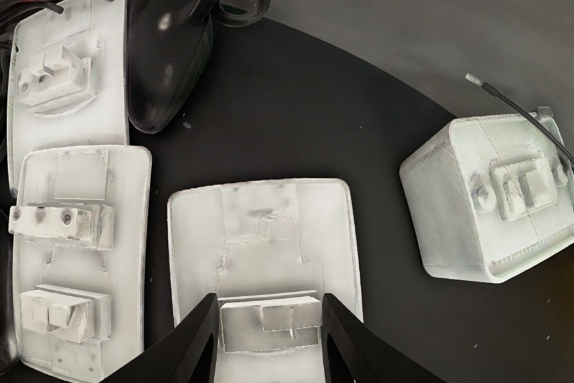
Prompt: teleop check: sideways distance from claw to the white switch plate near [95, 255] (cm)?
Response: left 8.4 centimeters

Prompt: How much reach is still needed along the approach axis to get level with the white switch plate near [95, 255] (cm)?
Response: about 2.4 centimeters

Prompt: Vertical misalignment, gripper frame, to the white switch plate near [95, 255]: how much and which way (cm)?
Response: up 0.3 centimeters

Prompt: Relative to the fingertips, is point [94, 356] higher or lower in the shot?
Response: lower

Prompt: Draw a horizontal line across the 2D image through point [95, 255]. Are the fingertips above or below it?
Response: below

